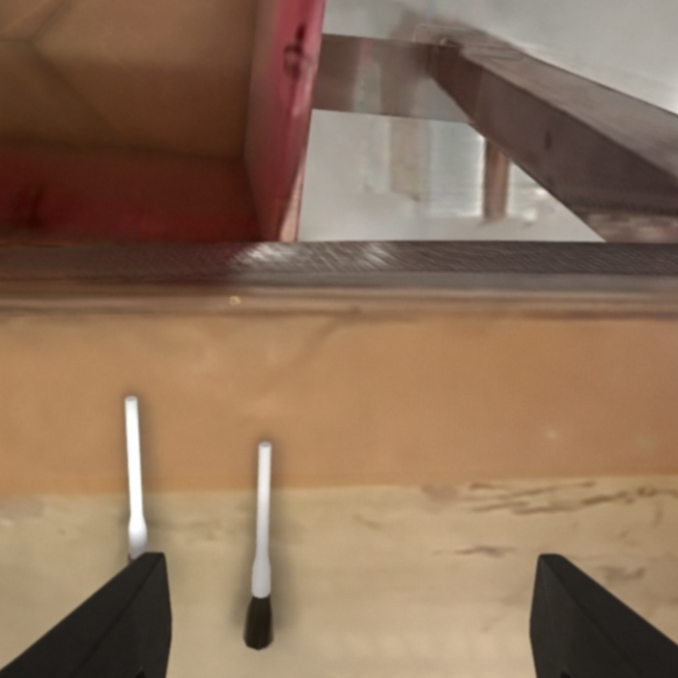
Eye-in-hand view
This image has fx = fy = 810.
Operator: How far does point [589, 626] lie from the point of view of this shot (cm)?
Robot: 9 cm
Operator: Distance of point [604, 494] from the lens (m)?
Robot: 0.19 m
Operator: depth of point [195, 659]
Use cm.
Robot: 21 cm
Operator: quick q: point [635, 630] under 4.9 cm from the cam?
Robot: no
